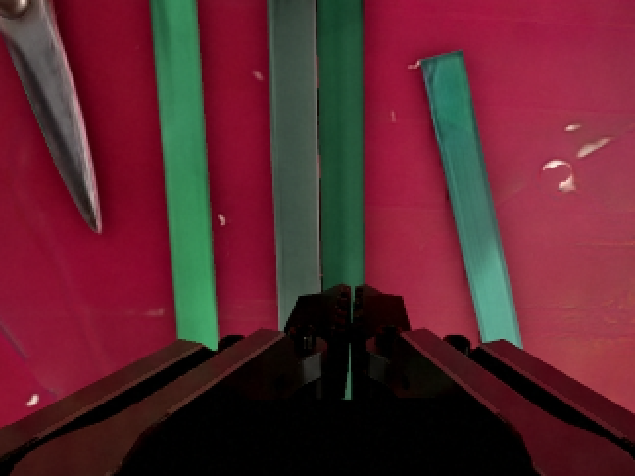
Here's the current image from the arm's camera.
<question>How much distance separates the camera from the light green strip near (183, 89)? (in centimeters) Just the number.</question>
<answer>16.3</answer>
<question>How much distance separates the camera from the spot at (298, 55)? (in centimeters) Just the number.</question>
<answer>15.6</answer>
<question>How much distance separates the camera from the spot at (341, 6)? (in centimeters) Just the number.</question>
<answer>15.2</answer>
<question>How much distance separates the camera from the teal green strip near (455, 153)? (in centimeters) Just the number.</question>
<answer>15.7</answer>
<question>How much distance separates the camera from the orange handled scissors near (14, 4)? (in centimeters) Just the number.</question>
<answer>15.6</answer>
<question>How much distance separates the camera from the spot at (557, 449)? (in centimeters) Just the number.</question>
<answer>4.3</answer>
